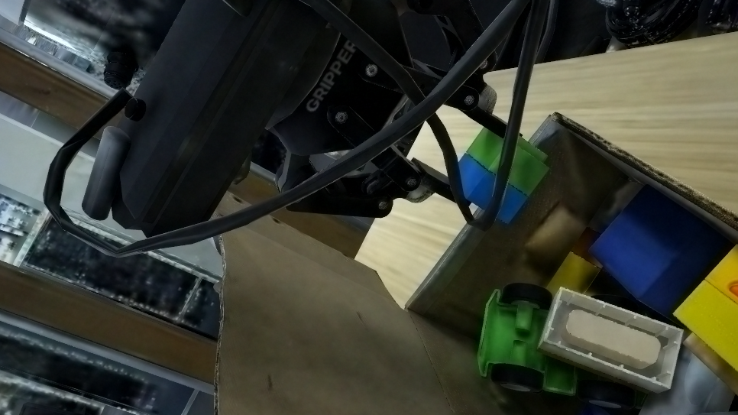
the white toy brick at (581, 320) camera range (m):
0.31
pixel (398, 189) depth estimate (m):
0.31
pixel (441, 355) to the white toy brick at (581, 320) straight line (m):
0.09
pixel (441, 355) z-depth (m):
0.36
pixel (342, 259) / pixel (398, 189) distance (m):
0.09
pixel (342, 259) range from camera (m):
0.38
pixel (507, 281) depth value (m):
0.39
